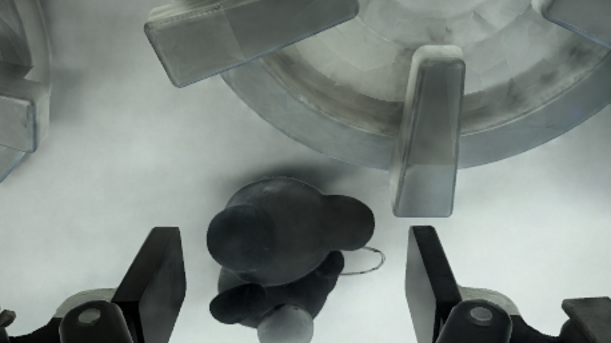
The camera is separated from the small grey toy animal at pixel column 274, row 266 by 7 inches.
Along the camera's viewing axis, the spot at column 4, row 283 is 9 inches out.
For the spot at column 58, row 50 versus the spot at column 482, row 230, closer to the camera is the spot at column 58, row 50.
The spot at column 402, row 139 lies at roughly 6 inches from the camera.
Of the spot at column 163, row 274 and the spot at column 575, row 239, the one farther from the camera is the spot at column 575, row 239.
